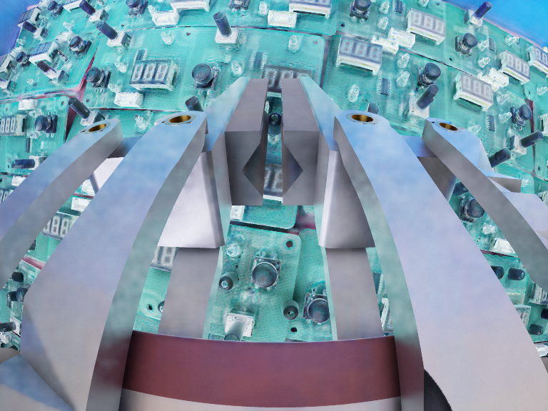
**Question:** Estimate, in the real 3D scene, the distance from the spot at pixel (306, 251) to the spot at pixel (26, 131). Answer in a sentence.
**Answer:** Measured point to point, the spot at pixel (306, 251) and the spot at pixel (26, 131) are 193 mm apart.

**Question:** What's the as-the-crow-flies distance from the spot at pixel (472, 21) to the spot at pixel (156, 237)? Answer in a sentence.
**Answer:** Taking depth into account, the spot at pixel (472, 21) and the spot at pixel (156, 237) are 207 mm apart.

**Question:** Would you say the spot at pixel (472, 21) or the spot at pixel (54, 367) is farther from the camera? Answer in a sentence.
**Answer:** Checking the spot at pixel (472, 21) against the spot at pixel (54, 367), the farther from the camera turns out to be the spot at pixel (472, 21).

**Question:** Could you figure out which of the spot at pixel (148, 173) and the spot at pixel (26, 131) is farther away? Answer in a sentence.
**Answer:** From the camera's viewpoint, the farther of the spot at pixel (148, 173) and the spot at pixel (26, 131) is the spot at pixel (26, 131).

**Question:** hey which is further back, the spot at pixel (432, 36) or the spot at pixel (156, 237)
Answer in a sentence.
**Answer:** Given the spot at pixel (432, 36) and the spot at pixel (156, 237), the farther one from the lens is the spot at pixel (432, 36).

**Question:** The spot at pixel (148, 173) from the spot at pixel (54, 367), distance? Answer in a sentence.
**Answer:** Going straight from the spot at pixel (148, 173) to the spot at pixel (54, 367) covers 24 mm.

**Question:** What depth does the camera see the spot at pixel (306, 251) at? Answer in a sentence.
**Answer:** The picture puts the spot at pixel (306, 251) at a depth of 122 mm.

